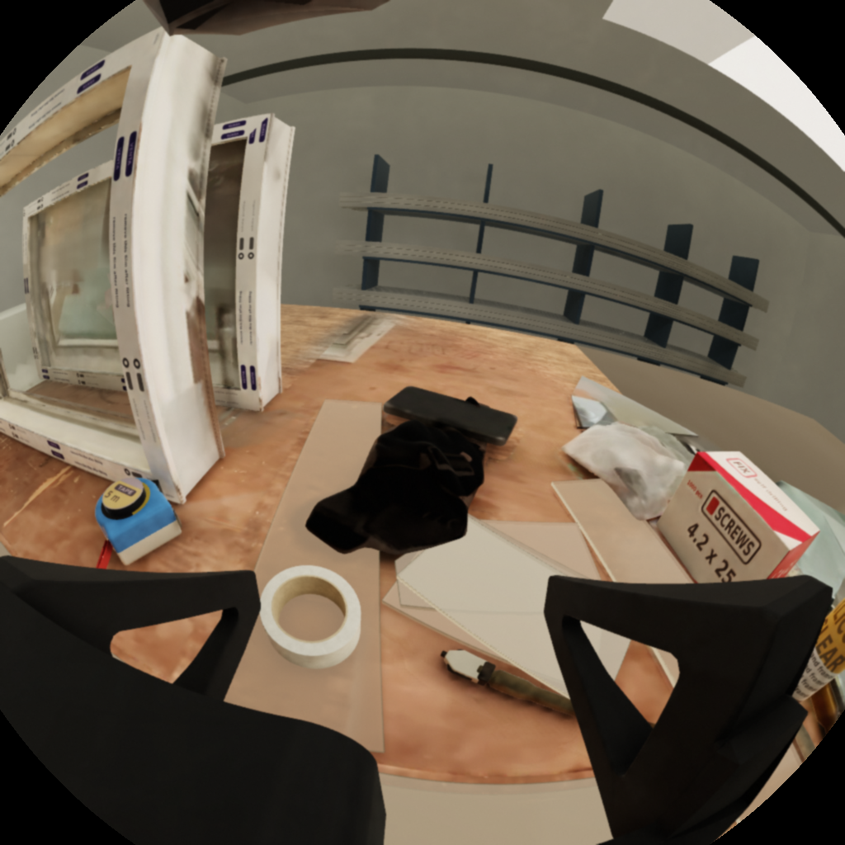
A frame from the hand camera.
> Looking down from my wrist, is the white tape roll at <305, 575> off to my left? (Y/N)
Y.
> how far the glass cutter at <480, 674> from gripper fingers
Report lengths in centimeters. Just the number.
11.4
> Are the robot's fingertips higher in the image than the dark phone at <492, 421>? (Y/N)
N.
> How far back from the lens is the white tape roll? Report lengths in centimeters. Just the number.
18.9
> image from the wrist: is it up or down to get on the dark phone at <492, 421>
up
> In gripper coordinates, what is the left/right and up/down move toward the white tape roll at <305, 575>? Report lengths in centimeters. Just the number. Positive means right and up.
[-6.3, -4.3]
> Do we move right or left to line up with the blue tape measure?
left
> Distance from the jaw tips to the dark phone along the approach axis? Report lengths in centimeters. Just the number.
29.2
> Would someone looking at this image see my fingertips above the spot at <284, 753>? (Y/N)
Y.
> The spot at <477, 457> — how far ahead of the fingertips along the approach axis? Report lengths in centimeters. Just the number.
22.8
